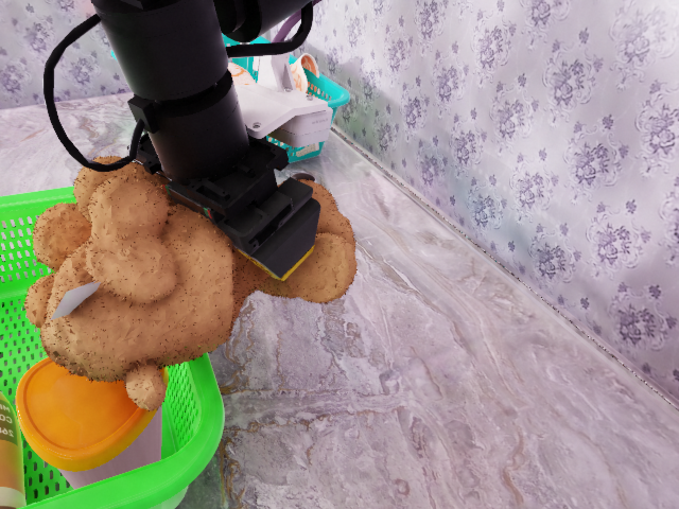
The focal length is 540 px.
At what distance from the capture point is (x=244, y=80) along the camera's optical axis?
0.846 meters

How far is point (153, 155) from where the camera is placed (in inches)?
13.88

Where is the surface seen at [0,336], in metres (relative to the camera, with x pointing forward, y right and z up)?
(0.531, -0.331, -0.080)

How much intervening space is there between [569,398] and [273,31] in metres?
0.912

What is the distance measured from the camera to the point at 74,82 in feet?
3.294

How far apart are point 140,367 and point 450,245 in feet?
1.574

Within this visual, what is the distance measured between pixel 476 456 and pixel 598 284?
250 mm

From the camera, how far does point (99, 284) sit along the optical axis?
11.31 inches

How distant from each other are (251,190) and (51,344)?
0.144 m

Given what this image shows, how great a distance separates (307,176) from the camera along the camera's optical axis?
1.441ft

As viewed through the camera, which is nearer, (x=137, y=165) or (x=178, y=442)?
(x=137, y=165)

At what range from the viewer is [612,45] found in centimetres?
50.9

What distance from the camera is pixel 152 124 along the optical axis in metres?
0.297

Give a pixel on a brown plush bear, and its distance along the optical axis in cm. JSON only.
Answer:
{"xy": [191, 290], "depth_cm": 30.9}

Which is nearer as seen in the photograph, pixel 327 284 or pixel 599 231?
pixel 327 284

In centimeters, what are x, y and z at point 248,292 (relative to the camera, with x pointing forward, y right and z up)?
(38.7, -6.4, -2.7)

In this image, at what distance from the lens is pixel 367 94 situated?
87.9 centimetres

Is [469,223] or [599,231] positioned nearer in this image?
[599,231]
